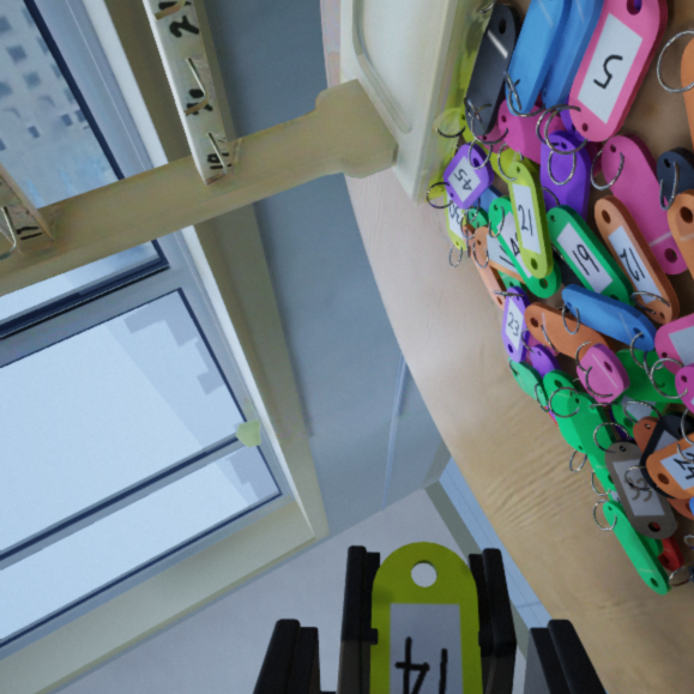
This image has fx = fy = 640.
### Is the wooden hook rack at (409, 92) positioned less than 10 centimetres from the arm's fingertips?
nope

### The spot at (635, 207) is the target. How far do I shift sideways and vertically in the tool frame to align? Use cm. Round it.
The sideways and vertical offset from the gripper's axis to the spot at (635, 207) is 8 centimetres to the right and 7 centimetres up.

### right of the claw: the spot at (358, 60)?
nope

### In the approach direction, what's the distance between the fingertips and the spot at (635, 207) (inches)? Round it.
Roughly 5 inches.

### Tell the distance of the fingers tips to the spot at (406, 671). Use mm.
Approximately 10 millimetres.

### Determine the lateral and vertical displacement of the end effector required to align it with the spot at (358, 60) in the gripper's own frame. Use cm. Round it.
Move 2 centimetres to the left and 13 centimetres up.

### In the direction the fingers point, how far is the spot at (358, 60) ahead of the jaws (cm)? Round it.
Estimated 27 centimetres.

